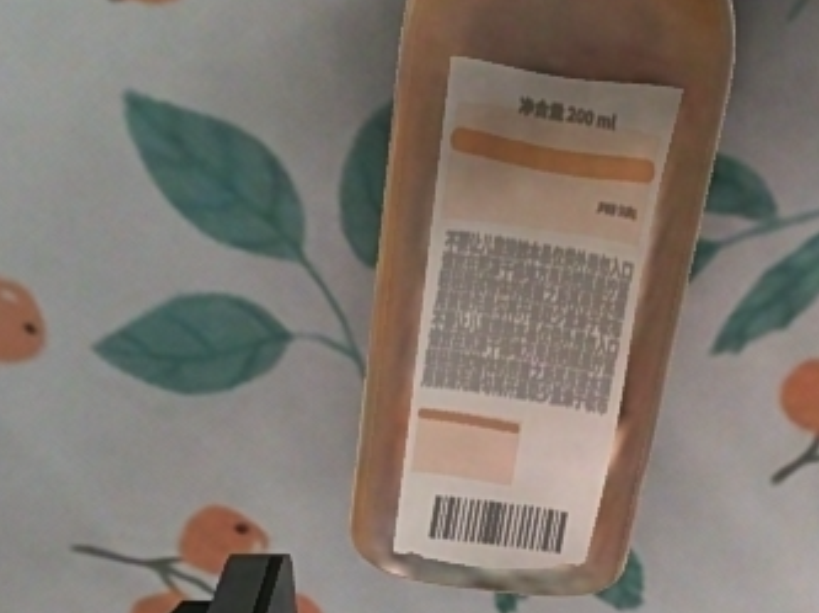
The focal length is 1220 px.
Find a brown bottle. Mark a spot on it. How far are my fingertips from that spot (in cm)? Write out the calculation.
Where the fingertips would meet: at (638, 578), depth ≈ 15.6 cm
Brown bottle: at (537, 471), depth ≈ 25.1 cm
Ahead = object depth - fingertip depth = 25.1 - 15.6 = 9.5 cm
Right of the fingertips ≈ -1.4 cm
Down from the fingertips ≈ 1.0 cm
Distance = √(ahead² + right² + down²) = √(9.5² + (-1.4)² + 1.0²) = 9.7 cm
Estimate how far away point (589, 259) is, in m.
0.233
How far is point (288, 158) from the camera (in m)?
0.267
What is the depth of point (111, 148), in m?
0.266
